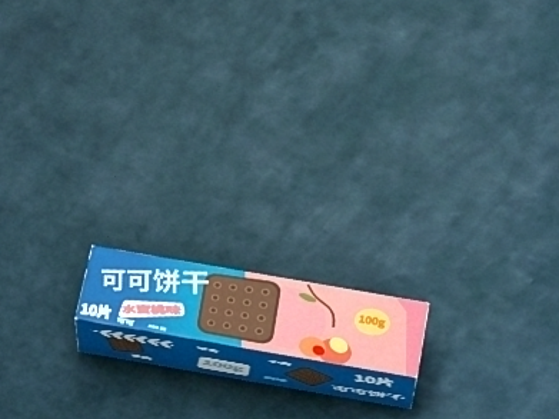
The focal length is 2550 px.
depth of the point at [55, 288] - 1.6 meters
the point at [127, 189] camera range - 1.6 meters
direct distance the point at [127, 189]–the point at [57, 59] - 0.1 meters
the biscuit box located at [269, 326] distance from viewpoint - 1.5 meters
